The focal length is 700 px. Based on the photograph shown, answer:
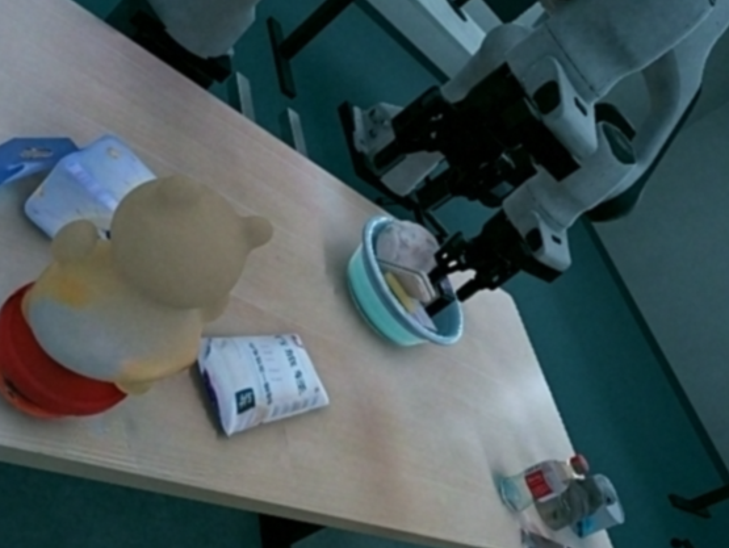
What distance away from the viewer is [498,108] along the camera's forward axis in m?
0.64

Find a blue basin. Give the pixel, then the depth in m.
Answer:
(386, 325), 1.015 m

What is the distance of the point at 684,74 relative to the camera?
98.4cm

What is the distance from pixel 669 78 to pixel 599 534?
80.2cm

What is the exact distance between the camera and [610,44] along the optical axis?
592 mm

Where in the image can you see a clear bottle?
(544, 485)

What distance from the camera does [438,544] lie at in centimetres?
90.6

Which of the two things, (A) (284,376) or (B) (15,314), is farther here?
(A) (284,376)

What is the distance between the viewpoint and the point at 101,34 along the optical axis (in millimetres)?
903

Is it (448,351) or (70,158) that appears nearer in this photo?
(70,158)

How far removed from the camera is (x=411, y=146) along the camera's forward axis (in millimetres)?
677

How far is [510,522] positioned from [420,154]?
66.0 cm

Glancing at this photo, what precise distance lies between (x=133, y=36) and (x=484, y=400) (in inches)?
31.86

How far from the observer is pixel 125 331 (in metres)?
0.48

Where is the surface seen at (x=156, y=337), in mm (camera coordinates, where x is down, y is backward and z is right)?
(44, -491, -146)

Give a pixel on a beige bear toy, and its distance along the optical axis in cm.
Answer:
(158, 279), 44.9 cm

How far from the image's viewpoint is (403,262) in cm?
106.5

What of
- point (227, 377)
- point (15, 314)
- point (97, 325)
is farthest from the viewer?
point (227, 377)

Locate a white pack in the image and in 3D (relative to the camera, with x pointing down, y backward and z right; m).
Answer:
(244, 400), at (0.128, -0.716, -0.122)

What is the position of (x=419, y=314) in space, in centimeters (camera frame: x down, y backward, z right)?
(6.0, -104.9, 8.2)

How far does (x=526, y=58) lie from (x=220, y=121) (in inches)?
21.29
